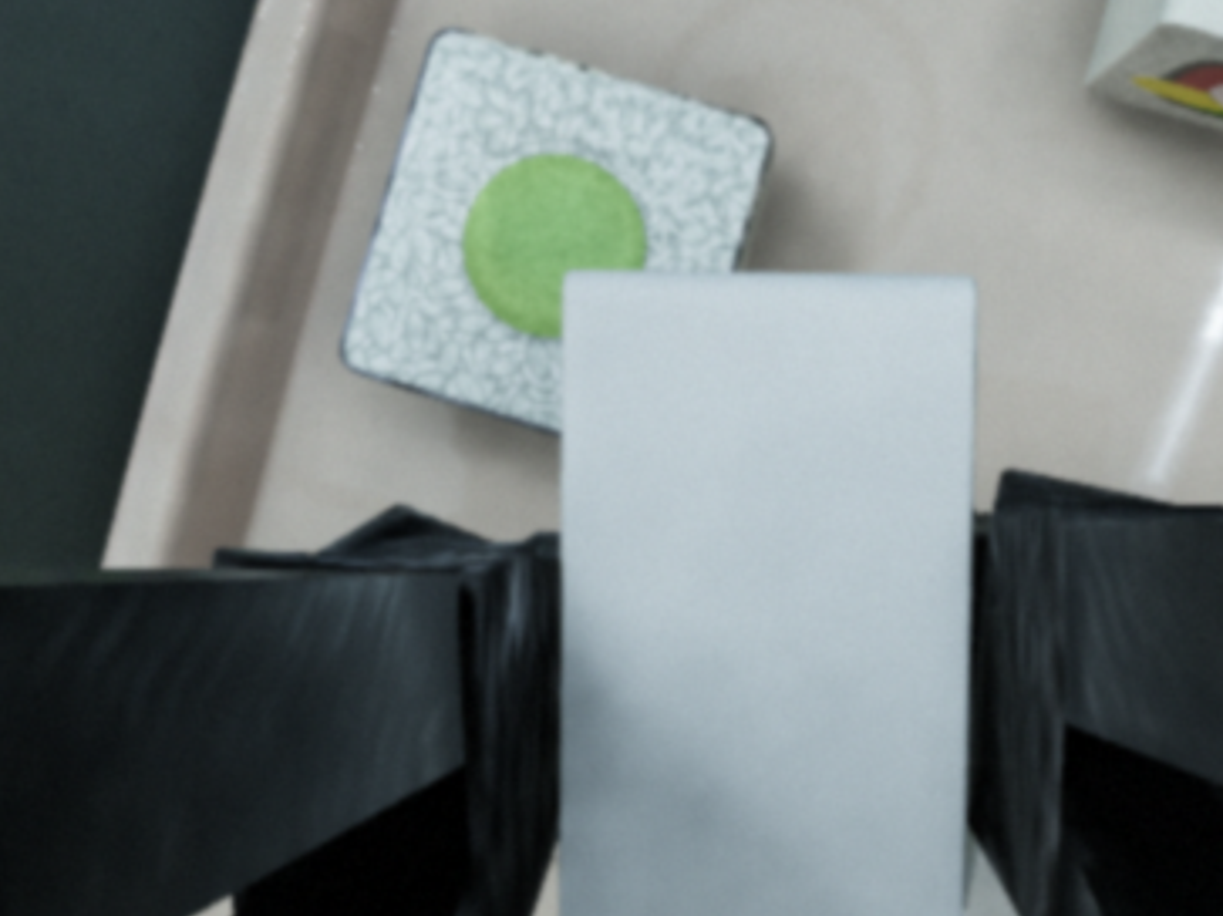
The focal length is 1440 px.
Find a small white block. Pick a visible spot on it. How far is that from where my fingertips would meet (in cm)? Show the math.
Where the fingertips would meet: at (762, 551), depth ≈ 9.6 cm
Small white block: at (796, 692), depth ≈ 7.5 cm
Ahead = object depth − fingertip depth = 7.5 − 9.6 = -2.1 cm
Right of the fingertips ≈ 0.2 cm
Down from the fingertips ≈ 0.4 cm
Total distance = √(ahead² + right² + down²) = √((-2.1)² + 0.2² + 0.4²) = 2.1 cm
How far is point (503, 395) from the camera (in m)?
0.148
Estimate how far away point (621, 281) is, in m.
0.075
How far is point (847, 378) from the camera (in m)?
0.075
